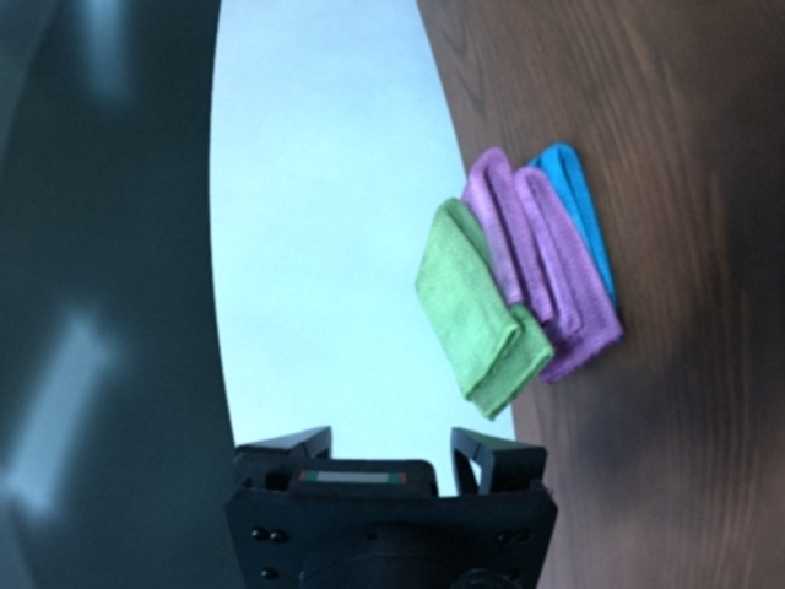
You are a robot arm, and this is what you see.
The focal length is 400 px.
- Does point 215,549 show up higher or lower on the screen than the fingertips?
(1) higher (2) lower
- (2) lower
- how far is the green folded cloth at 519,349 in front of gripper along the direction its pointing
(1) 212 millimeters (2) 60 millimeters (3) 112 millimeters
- (2) 60 millimeters
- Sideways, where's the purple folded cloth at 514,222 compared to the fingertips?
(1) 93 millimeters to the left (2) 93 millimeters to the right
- (2) 93 millimeters to the right
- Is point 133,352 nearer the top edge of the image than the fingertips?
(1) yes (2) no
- (1) yes
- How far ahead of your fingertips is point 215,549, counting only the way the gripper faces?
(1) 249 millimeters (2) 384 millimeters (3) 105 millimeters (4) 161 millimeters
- (4) 161 millimeters
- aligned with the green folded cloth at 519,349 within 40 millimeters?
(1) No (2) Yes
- (1) No
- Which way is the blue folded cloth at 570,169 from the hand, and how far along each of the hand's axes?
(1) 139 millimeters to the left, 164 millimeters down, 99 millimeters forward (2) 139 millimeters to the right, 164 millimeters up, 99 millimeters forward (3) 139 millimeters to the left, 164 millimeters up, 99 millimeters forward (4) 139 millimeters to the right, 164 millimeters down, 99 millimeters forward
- (2) 139 millimeters to the right, 164 millimeters up, 99 millimeters forward
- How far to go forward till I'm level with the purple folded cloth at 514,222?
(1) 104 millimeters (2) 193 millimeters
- (1) 104 millimeters
